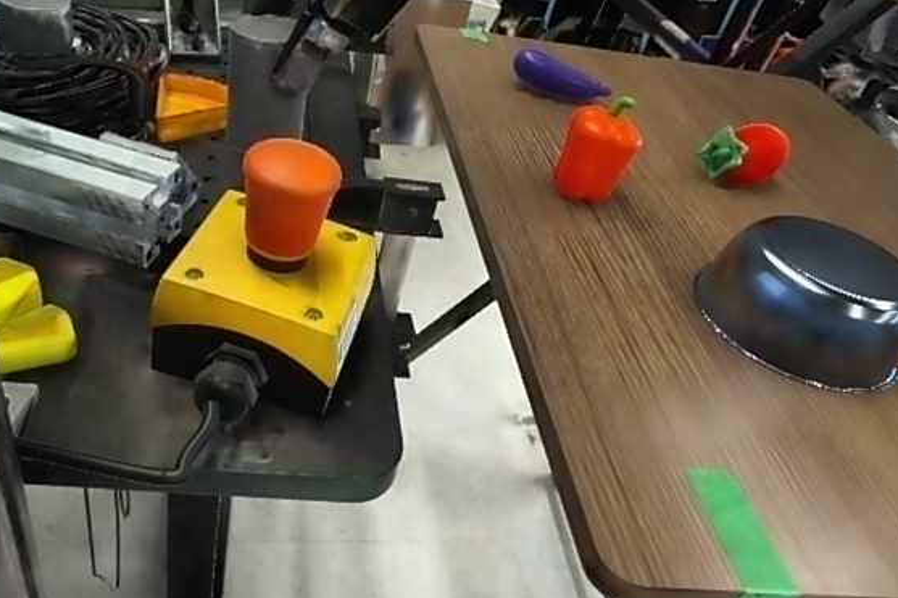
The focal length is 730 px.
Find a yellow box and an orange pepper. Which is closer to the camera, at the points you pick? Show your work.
Yellow box: at (270, 340), depth ≈ 29.2 cm
Orange pepper: at (602, 145), depth ≈ 47.9 cm
Depths: 29.2 < 47.9
Closer: yellow box
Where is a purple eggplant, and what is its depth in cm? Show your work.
Location: (550, 79)
Edges: (514, 57), (595, 98)
Size in the image = √((595 − 514)² + (98 − 57)²) = 91 px
True size ≈ 8.0 cm
Depth = focal length × true size / size in the image = 730 × 8.0 / 91 = 64.2 cm
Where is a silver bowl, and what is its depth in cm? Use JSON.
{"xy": [858, 329], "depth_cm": 37.7}
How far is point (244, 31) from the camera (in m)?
0.37
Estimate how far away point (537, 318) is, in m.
0.40
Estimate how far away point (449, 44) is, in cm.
72.0
